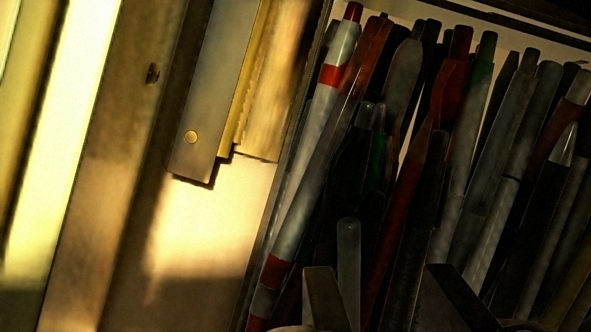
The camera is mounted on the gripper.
[INFO] lateral correction for the black pen seen at 535,217: Right.
[INFO] the surface at 544,323 vertical alignment error from the gripper axis, hand camera: Down 5.5 centimetres.
[INFO] the pen seen at 473,205 L-R distance from jaws: Right 5.9 centimetres.
